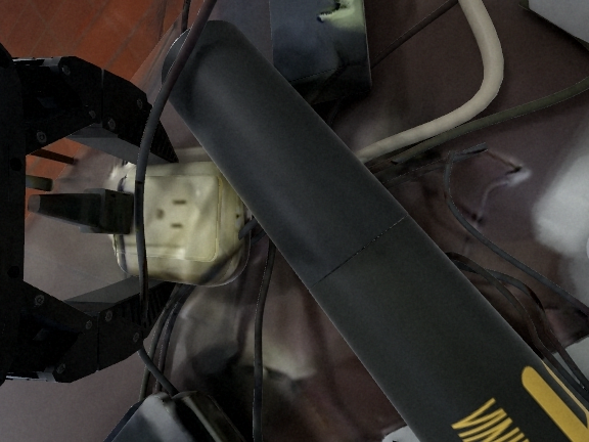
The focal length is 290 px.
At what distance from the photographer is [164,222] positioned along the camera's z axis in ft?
0.520

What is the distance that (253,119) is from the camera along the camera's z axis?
0.109m

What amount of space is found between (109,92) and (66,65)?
0.077 feet

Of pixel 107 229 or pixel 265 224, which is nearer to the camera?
pixel 265 224

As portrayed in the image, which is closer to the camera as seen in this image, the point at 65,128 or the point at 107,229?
the point at 65,128

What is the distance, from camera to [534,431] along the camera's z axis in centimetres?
8.3

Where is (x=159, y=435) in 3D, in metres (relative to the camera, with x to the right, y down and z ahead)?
(-0.068, 0.106, 0.141)

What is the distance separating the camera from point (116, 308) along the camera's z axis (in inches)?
4.86

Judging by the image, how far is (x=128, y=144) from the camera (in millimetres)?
135

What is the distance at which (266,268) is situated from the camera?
14.6 centimetres

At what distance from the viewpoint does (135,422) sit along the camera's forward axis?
0.145 meters

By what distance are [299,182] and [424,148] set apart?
76 mm

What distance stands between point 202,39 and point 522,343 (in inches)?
6.23

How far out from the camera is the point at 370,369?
10.4 cm

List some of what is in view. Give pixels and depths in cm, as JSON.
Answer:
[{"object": "black tube", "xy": [403, 329], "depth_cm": 9.2}, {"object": "dark grey power plug", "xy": [102, 212], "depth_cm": 15.0}]

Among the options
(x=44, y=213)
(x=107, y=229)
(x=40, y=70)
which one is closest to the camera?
(x=40, y=70)

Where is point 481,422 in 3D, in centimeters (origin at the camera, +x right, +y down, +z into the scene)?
(5.1, 5.6, 8.5)

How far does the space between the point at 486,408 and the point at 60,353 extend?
0.438ft
